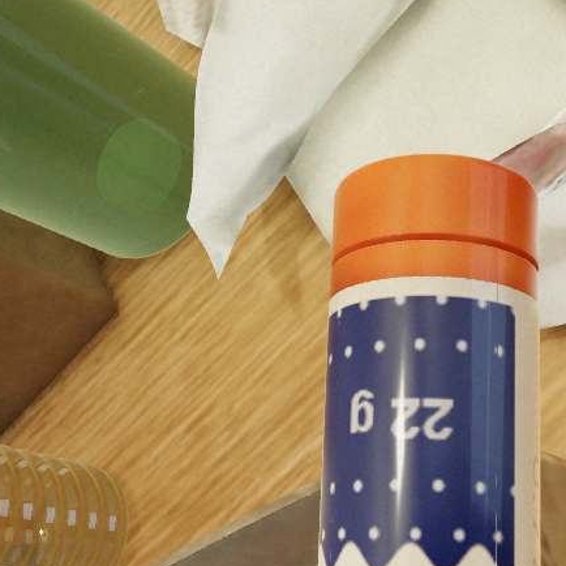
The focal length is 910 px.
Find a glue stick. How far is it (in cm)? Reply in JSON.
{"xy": [438, 548], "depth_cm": 9.2}
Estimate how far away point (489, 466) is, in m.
0.096
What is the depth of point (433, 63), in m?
0.340
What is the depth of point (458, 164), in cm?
10.0
